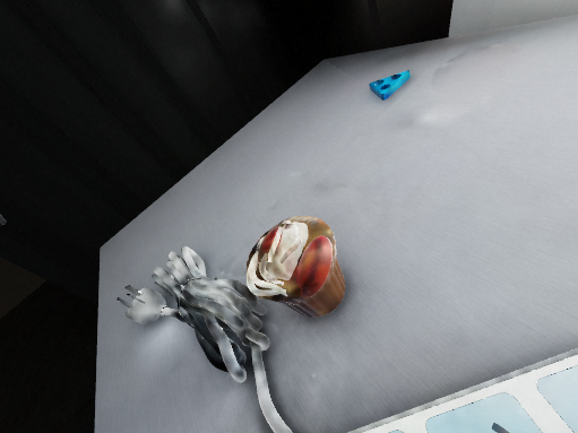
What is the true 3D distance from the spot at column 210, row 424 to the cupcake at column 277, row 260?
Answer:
0.122 m
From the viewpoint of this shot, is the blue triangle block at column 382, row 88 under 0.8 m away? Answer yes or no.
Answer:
yes
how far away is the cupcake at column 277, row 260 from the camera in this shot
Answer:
0.162 m
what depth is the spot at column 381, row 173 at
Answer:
0.259 m
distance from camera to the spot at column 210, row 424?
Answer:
0.172 m
